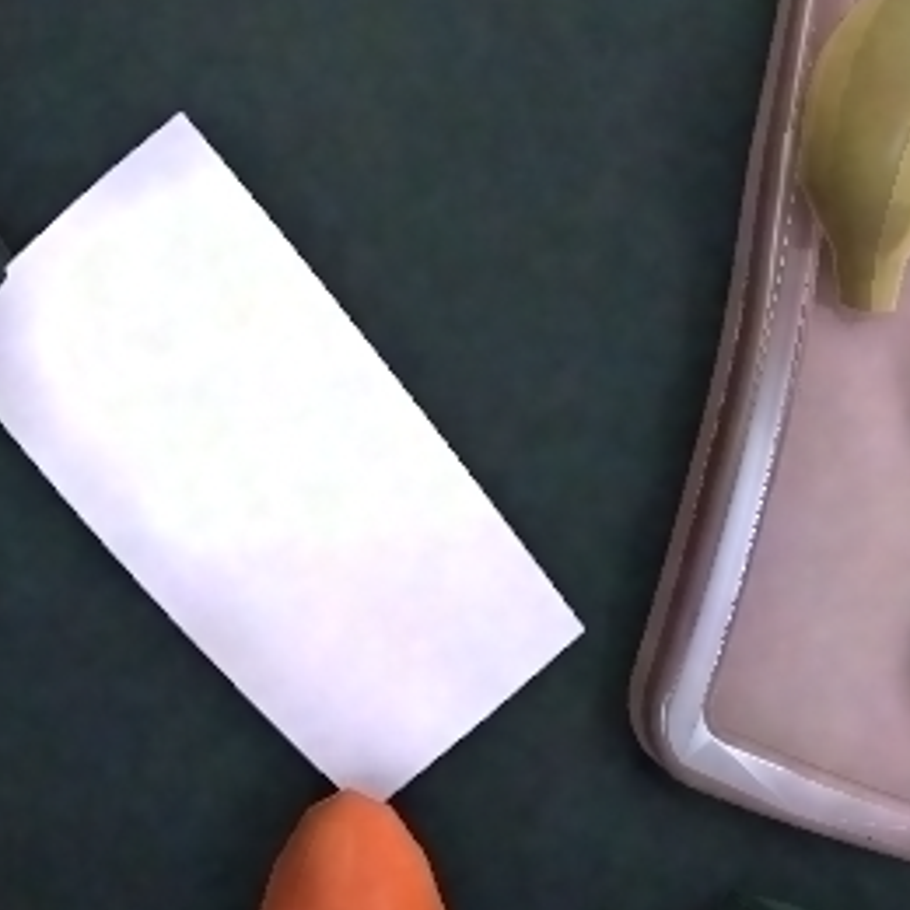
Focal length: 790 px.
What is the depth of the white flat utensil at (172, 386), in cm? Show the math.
Actual size: about 5.1 cm
Opposite edges: (52, 485), (311, 273)
Size in the image = sqrt((311 - 52)^2 + (485 - 273)^2) = 335 px
Depth = focal length * actual size / size in the image = 790 * 5.1 / 335 = 12.0 cm
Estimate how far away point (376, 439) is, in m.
0.117
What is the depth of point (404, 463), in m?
0.118
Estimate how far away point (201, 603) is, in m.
0.116
